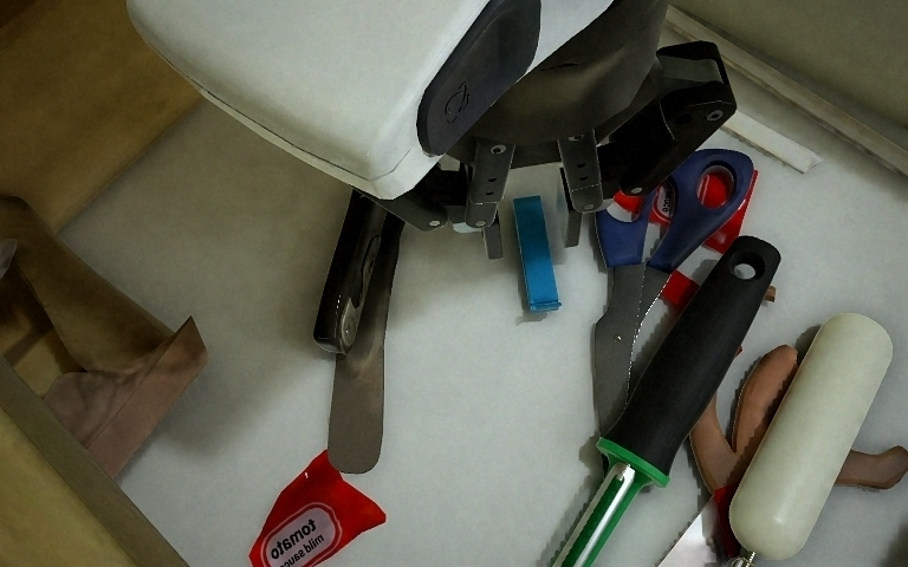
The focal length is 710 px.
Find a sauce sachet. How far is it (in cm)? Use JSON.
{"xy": [311, 506], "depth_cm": 30.3}
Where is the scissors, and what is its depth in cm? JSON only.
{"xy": [610, 337], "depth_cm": 31.7}
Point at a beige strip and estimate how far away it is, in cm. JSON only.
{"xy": [767, 77], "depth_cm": 36.3}
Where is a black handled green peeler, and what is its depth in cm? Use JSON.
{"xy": [718, 336], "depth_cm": 29.0}
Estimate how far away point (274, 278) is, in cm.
34.9
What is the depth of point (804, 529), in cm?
26.1
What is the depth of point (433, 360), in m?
0.325
